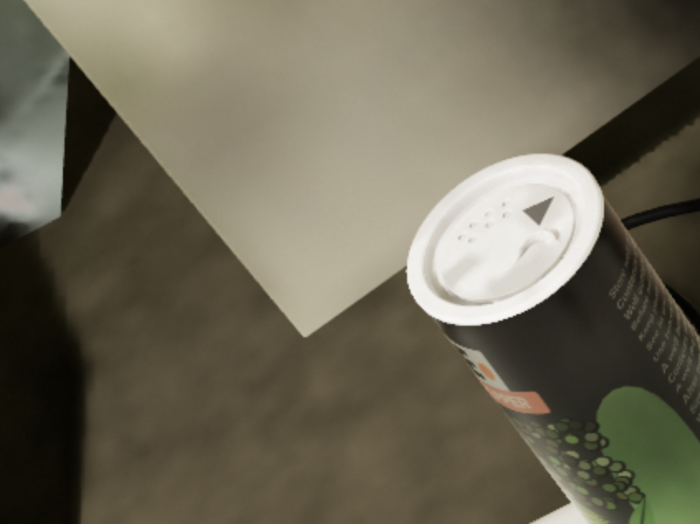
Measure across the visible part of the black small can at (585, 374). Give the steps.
Actual span ≈ 4.0 cm
Edge pixels: (516, 428), (676, 305)
Apparent span = √((676 - 516)² + (428 - 305)²) = 202 px
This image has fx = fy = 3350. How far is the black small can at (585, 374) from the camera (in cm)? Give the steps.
Depth = focal length × actual span / apparent span = 3350 × 4.0 / 202 = 66.3 cm
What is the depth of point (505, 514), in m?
2.002
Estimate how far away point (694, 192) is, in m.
2.117
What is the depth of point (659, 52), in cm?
190.9
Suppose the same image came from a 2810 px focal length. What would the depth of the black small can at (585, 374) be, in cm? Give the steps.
Depth = focal length × actual span / apparent span = 2810 × 4.0 / 202 = 55.6 cm
